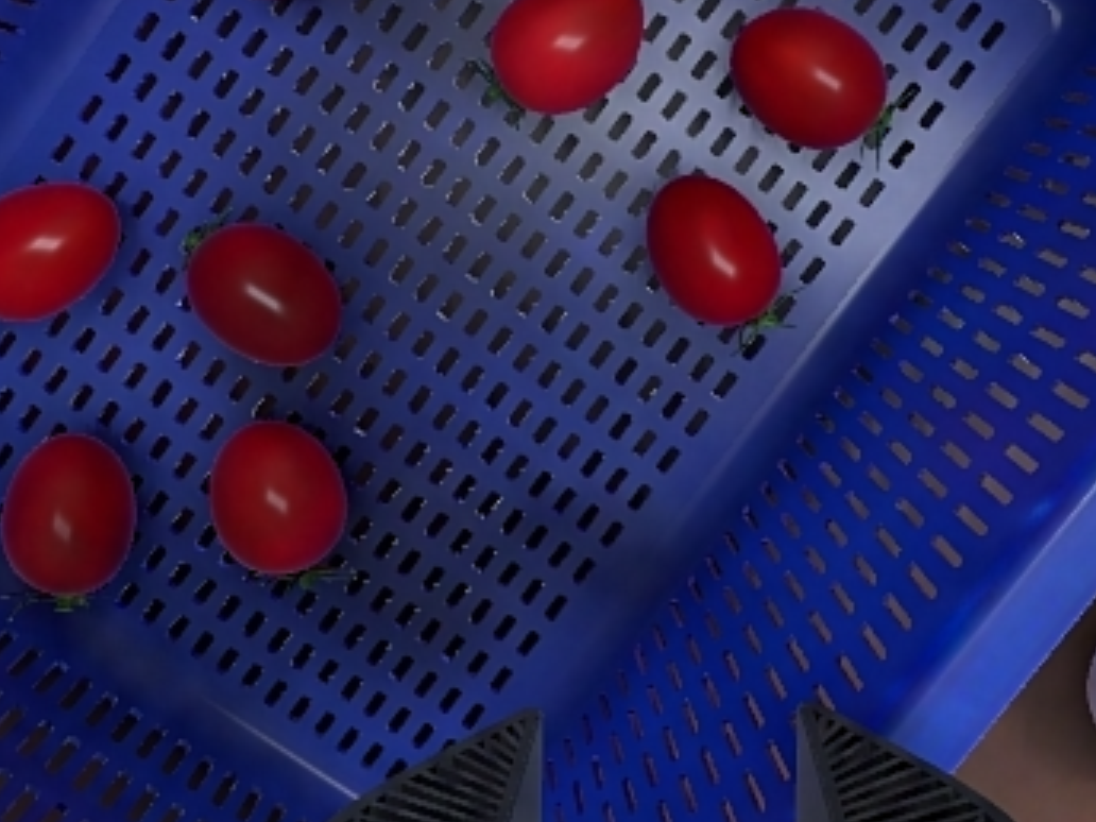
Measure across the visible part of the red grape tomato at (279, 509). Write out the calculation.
Actual size ≈ 3.9 cm
Endpoints: (257, 421), (297, 579)
Size in the image = √((297 - 257)² + (579 - 421)²) = 163 px
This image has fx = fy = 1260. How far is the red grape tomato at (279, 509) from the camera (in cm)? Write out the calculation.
Depth = focal length · actual size / size in the image = 1260 · 3.9 / 163 = 30.1 cm
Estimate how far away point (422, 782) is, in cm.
18.3
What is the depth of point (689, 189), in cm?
28.7
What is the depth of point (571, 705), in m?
0.321
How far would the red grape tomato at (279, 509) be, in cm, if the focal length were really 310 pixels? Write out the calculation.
Depth = focal length · actual size / size in the image = 310 · 3.9 / 163 = 7.4 cm
